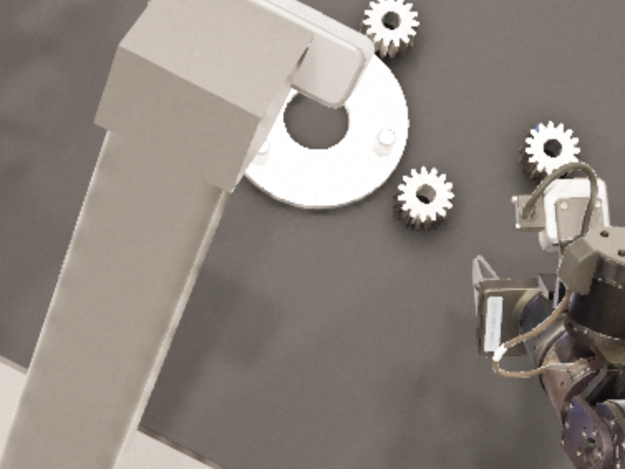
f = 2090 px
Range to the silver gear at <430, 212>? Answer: 152cm
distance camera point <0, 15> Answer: 156cm
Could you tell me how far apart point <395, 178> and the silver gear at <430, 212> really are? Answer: 5cm
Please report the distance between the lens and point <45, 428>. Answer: 124cm
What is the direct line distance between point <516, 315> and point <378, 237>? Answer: 20cm
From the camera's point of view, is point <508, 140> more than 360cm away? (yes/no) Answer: no
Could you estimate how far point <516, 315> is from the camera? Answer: 136cm
